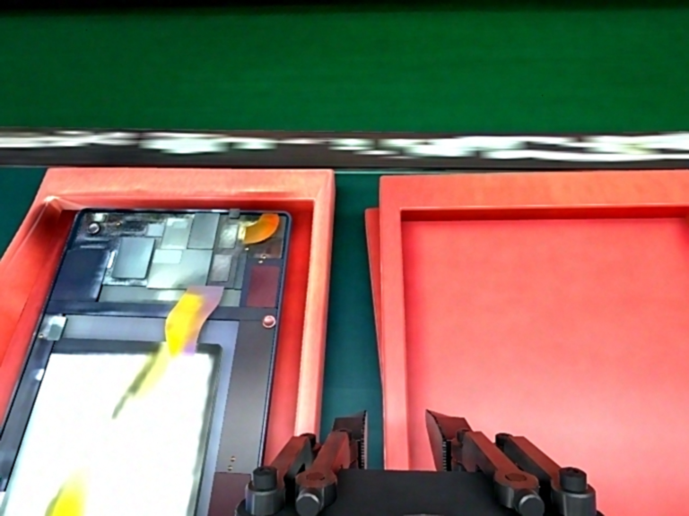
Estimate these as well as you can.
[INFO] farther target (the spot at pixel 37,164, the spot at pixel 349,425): the spot at pixel 37,164
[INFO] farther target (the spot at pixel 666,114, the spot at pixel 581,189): the spot at pixel 666,114
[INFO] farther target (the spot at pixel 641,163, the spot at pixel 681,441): the spot at pixel 641,163
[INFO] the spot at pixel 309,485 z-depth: 11.8 cm
